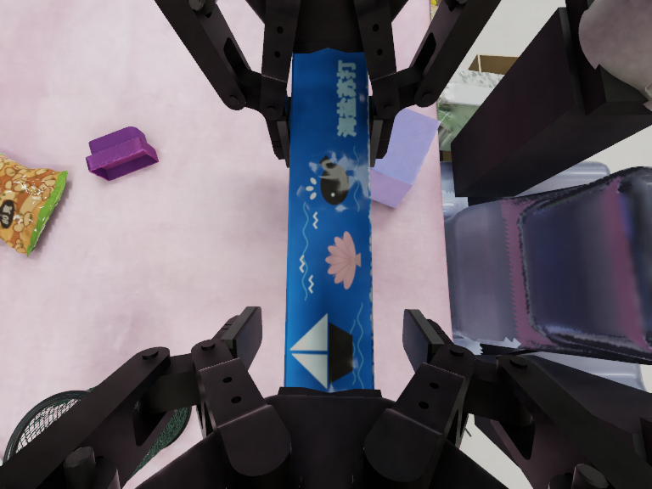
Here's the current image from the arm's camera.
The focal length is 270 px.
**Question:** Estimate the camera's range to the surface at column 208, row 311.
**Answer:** 0.299 m

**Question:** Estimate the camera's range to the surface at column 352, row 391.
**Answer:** 0.082 m

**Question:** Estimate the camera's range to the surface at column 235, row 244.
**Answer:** 0.310 m

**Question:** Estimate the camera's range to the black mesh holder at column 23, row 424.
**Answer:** 0.195 m

